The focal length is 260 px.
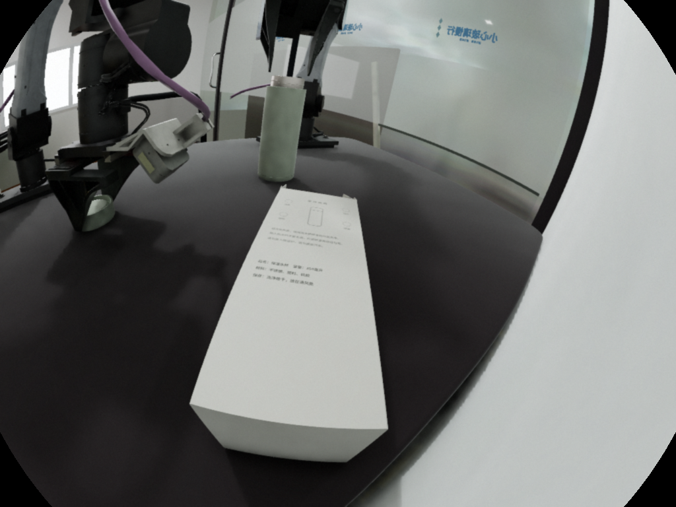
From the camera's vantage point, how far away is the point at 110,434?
81 mm

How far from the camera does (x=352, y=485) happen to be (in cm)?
9.8

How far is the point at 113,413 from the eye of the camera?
92 millimetres

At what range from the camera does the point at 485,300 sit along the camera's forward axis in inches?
9.69

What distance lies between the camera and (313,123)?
59.0 cm

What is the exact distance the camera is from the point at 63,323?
0.119m

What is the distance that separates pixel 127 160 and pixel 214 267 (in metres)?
0.183

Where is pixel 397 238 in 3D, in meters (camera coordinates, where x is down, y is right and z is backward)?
(-0.018, 0.072, -0.317)

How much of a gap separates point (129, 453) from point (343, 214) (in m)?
0.208

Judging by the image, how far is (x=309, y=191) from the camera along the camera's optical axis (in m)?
0.388

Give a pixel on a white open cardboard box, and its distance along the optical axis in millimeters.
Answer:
(310, 351), 92 millimeters

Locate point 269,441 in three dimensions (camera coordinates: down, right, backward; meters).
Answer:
(0.074, -0.027, -0.083)

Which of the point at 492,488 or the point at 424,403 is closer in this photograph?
the point at 492,488

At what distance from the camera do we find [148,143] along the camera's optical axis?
164mm

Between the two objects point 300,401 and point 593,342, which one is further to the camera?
point 300,401

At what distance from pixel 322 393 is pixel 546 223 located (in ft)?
2.888

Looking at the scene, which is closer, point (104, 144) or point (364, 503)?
point (364, 503)

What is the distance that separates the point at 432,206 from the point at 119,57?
0.474 meters
